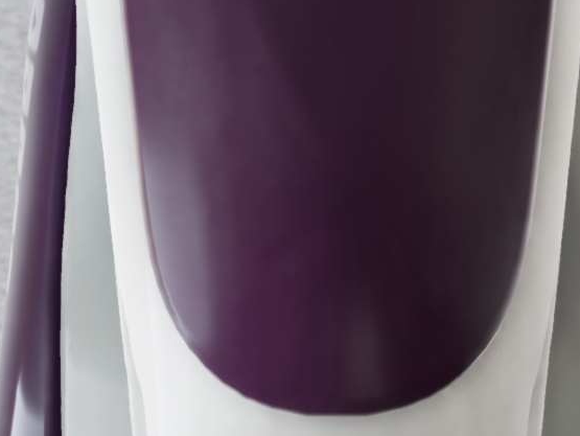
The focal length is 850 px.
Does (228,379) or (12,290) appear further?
(12,290)

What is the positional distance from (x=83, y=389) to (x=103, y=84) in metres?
0.070

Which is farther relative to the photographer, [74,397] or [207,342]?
[74,397]

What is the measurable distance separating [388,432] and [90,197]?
0.240 ft

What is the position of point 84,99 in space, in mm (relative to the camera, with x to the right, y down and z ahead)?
(-29, -17, 123)

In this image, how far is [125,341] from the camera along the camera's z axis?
0.234 feet

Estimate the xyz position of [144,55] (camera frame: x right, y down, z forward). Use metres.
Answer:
(-0.009, -0.010, 0.055)

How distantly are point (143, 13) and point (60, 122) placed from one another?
0.077 m

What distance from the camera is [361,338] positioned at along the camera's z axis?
57 millimetres

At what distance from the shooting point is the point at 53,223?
0.129m

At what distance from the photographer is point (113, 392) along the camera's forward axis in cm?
12.3

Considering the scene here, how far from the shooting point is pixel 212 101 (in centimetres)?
5.3

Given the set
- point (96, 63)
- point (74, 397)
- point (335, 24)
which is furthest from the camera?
point (74, 397)

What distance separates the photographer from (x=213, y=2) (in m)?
0.051

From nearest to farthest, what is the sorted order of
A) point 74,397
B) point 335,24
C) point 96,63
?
point 335,24
point 96,63
point 74,397

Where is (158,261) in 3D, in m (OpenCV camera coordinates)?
(-0.009, 0.003, 0.060)

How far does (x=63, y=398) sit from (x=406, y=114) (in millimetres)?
97

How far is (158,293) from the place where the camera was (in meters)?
0.065

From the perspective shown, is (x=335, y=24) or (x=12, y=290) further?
(x=12, y=290)

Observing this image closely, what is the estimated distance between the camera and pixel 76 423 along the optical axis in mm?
130

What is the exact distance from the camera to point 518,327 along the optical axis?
2.55 inches

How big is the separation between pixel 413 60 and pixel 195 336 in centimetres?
2.5
